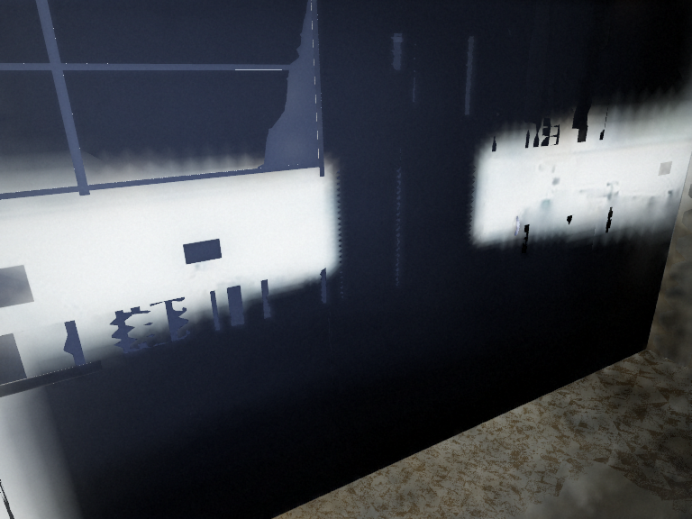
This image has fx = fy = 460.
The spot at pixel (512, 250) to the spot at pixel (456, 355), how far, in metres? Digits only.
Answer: 0.57
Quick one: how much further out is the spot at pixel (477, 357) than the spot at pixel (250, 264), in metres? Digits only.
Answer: 0.72
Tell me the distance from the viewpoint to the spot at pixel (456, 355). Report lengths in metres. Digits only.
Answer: 2.20
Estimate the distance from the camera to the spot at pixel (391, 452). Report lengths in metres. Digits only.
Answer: 2.18
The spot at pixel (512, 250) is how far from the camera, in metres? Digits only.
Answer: 2.17
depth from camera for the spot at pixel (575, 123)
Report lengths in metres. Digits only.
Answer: 2.12
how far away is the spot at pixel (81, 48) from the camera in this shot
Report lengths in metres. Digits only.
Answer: 1.16
